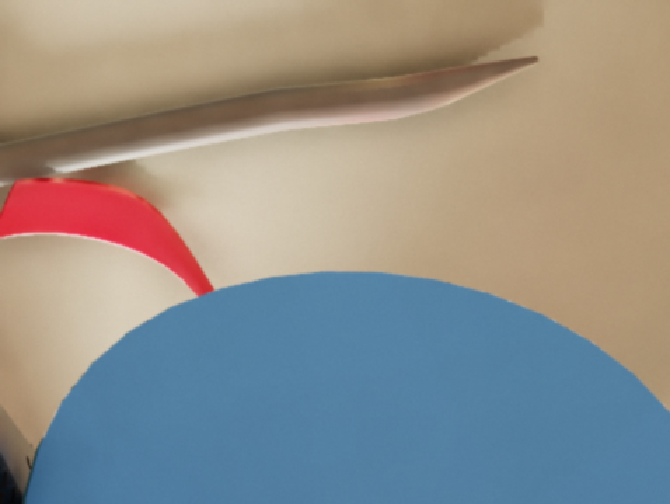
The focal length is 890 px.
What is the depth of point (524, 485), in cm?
10.5
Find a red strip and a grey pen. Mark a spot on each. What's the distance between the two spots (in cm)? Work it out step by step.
Red strip: at (126, 209), depth ≈ 17.8 cm
Grey pen: at (196, 125), depth ≈ 16.7 cm
Gap across the image ≈ 2.3 cm
Depth gap = 17.8 − 16.7 = 1.1 cm
Straight-line distance = √(gap across the image² + depth gap²) = √(2.3² + 1.1²) = 2.5 cm
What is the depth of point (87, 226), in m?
0.176
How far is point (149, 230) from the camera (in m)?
0.181
